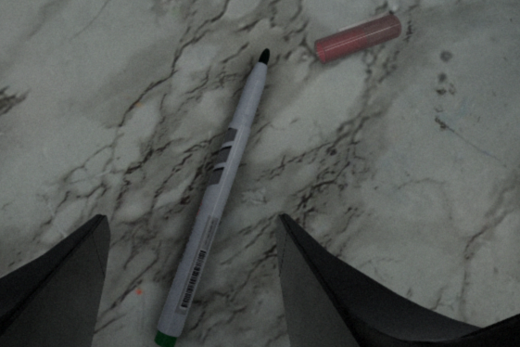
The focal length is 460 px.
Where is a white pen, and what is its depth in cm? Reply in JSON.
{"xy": [192, 275], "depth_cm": 19.2}
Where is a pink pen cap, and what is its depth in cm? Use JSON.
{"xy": [336, 50], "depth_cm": 21.7}
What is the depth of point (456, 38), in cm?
23.7
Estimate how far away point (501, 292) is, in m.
0.21
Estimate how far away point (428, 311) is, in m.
0.07
